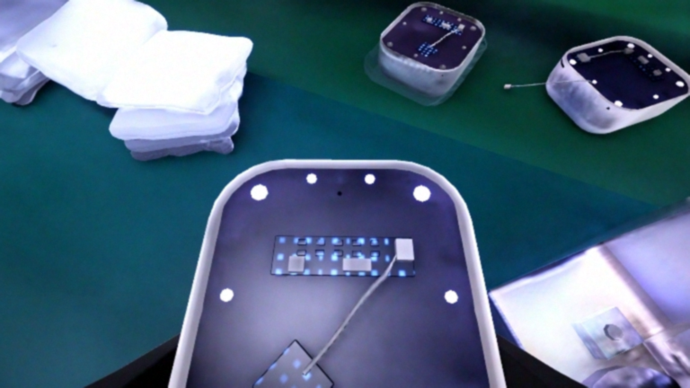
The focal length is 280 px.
Query: what is distance of the white bag at (172,82) to the camera
Round it.
Result: About 24 cm
Query: Estimate the camera's range to the white housing at (198,297). Round it.
Result: About 9 cm
Query: Who's closer to the camera, the spot at (297,297) or the spot at (232,17)?
Result: The spot at (297,297)
Query: Tell me the distance from the viewpoint to the spot at (402,358). Round it.
Result: About 8 cm
Query: depth check: the spot at (666,23) beyond the spot at (518,82)? Answer yes or no.
Result: Yes
Query: Is the spot at (471,10) less than 63 cm out from the lens? Answer yes or no.
Result: Yes
Query: how far apart the white bag at (172,82) and the white housing at (198,297)
Round it.
Result: About 22 cm
Query: The spot at (561,284) is less than 8 cm from camera, true? Answer yes or no.
Result: No
